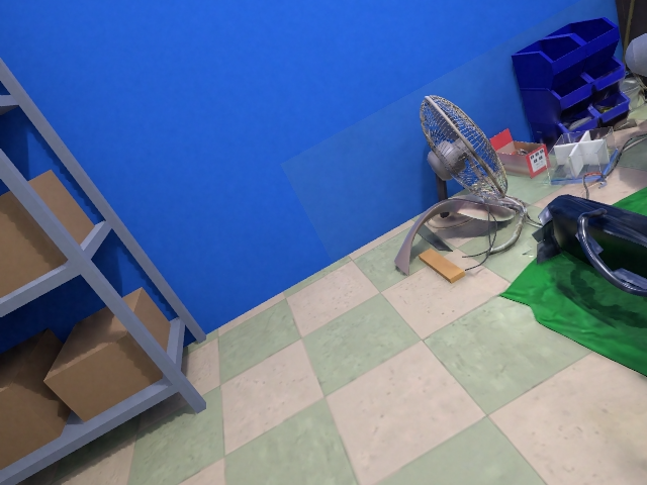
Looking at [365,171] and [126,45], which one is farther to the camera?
[365,171]

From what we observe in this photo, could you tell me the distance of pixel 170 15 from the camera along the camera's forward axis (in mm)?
1329

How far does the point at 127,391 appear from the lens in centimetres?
130.0

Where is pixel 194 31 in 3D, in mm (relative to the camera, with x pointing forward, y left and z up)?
(1359, 402, 658)

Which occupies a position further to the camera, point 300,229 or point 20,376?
point 300,229

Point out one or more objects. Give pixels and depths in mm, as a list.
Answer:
- floor fan (445, 160): 1433 mm
- large dark plastic panel (619, 237): 942 mm
- clear plastic parts bin (585, 160): 1388 mm
- mudguard (401, 262): 1451 mm

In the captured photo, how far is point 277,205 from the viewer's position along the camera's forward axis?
1.607m

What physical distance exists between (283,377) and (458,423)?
21.56 inches

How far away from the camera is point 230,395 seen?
1315 millimetres

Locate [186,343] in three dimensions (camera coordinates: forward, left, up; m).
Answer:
(1.698, 0.534, -0.392)

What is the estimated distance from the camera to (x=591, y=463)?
0.729 metres

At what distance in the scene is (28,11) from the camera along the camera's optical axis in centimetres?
124.2

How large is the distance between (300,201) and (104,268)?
731 millimetres

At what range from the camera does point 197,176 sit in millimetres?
1503

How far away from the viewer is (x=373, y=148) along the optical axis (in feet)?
5.331

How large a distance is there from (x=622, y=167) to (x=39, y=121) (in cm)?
182.5

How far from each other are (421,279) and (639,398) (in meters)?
0.674

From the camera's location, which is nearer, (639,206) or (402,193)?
(639,206)
